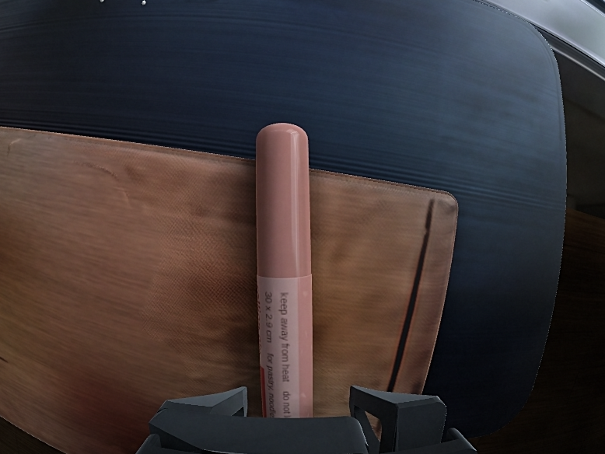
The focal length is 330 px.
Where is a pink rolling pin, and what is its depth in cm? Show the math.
Location: (290, 275)
Endpoints: (257, 271), (310, 270)
Size in the image = √((310 − 257)² + (271 − 270)²) = 53 px
Actual size ≈ 2.8 cm
Distance = focal length × actual size ÷ size in the image = 330 × 2.8 ÷ 53 = 17.4 cm
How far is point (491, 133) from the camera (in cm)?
22.3
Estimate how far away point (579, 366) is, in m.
0.851
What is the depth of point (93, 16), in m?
0.231
